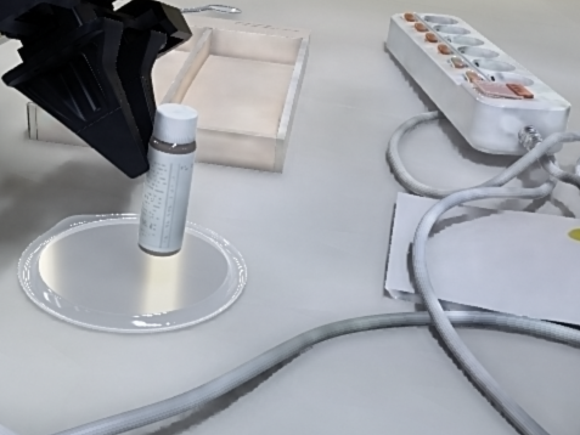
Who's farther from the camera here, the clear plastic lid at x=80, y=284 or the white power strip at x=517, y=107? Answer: the white power strip
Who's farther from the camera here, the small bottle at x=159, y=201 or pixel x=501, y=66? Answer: pixel x=501, y=66
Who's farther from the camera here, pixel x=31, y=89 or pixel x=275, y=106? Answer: pixel x=275, y=106
